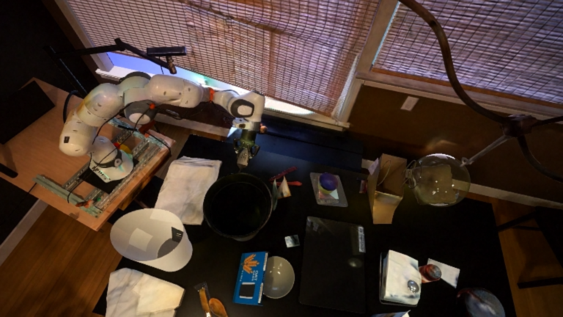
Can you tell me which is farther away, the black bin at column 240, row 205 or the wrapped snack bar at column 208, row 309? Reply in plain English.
Probably the black bin.

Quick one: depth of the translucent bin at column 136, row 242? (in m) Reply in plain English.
About 1.0 m from the camera.

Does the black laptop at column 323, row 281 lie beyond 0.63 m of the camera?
Yes

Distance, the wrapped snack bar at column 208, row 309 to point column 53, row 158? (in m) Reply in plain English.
I'd say 1.2 m.

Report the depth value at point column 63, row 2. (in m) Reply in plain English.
The camera is 1.6 m from point column 63, row 2.

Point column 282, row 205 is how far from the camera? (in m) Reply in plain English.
The camera is 1.3 m from point column 282, row 205.

